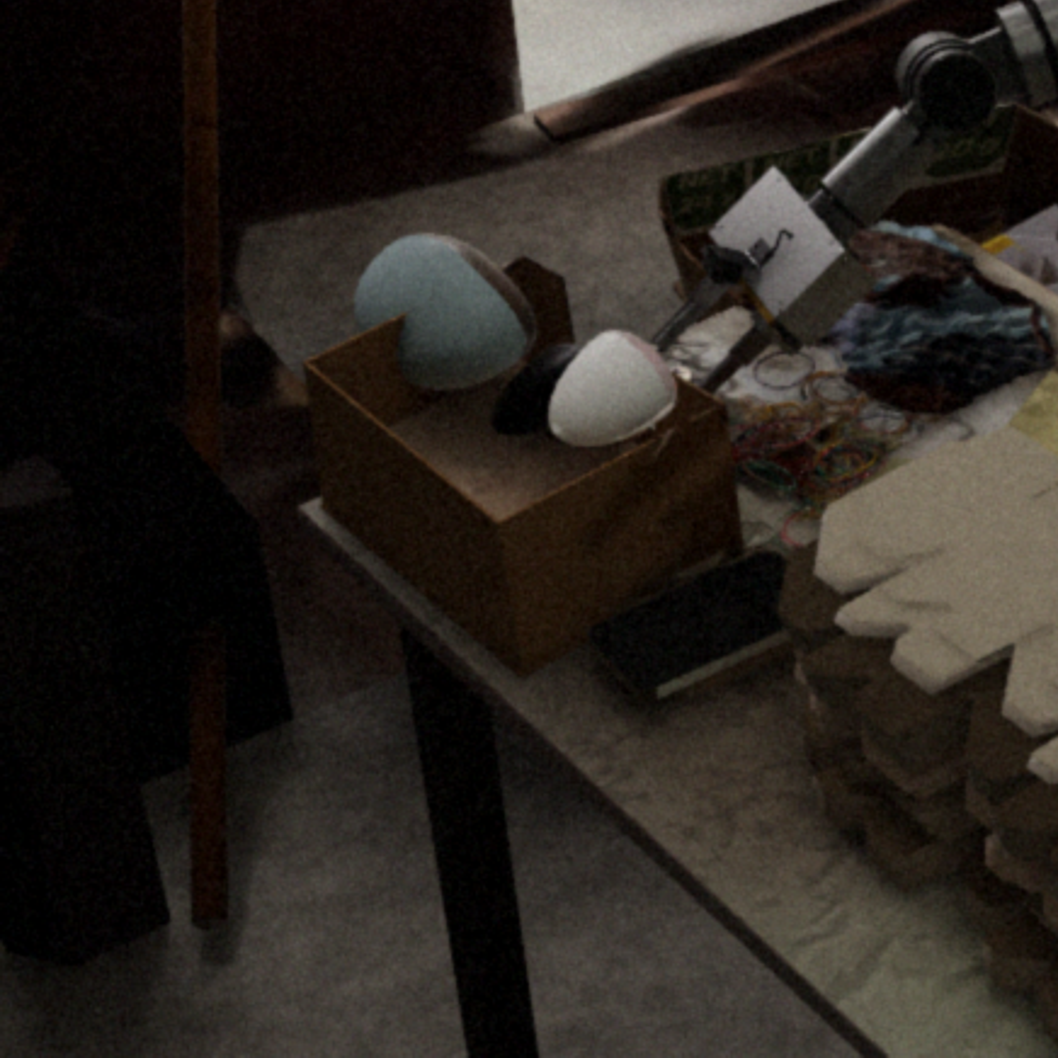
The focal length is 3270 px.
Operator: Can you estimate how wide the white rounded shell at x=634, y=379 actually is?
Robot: 9 cm
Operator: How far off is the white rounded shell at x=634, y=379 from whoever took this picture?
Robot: 227 cm
